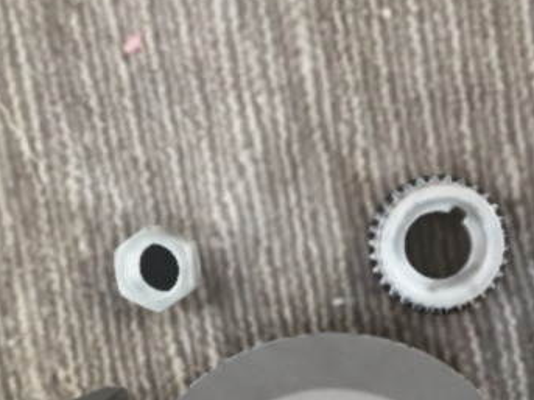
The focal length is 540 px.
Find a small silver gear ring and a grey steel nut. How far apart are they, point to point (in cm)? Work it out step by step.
Small silver gear ring: pixel (441, 229), depth ≈ 13.3 cm
Grey steel nut: pixel (154, 252), depth ≈ 13.9 cm
Difference in the image plane ≈ 7.3 cm
Depth difference = 13.9 - 13.3 = 0.6 cm
Straight-line distance = sqrt(difference in the image plane^2 + depth difference^2) = sqrt(7.3^2 + 0.6^2) = 7.3 cm
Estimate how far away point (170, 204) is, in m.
0.140
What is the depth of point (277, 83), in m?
0.132
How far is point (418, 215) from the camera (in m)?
0.133
